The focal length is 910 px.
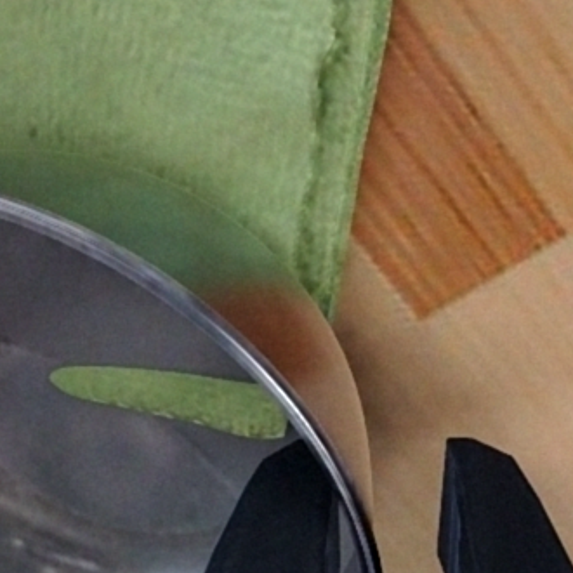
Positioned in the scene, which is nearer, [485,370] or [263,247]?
[263,247]

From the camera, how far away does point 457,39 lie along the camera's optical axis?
5.57 inches

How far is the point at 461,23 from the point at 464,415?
0.238 feet

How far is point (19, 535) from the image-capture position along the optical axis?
20.1cm

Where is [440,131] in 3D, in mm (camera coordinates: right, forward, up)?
(25, 149, 25)

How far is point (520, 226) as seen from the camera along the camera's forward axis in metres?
0.152

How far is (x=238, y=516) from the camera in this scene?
12.2 cm

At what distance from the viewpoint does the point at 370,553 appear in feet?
0.389

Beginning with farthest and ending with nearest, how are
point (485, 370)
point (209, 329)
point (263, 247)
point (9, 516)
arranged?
point (9, 516)
point (485, 370)
point (263, 247)
point (209, 329)

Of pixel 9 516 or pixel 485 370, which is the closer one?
pixel 485 370

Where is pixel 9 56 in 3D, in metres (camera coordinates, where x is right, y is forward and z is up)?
(-0.044, 0.156, 0.037)

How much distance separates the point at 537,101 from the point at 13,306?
103mm

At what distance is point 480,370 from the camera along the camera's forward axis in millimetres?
166

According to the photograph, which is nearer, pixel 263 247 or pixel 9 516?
pixel 263 247

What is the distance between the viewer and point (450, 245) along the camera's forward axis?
15.7 centimetres

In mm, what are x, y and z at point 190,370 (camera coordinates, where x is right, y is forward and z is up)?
(-18, 175, -16)

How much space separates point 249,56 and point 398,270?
4.5cm

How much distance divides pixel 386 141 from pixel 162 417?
71mm

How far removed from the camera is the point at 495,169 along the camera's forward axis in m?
0.149

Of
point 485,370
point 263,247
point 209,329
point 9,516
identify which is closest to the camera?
point 209,329

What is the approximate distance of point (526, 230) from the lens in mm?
152

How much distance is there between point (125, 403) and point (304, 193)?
0.194ft

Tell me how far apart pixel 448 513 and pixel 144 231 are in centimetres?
6.2
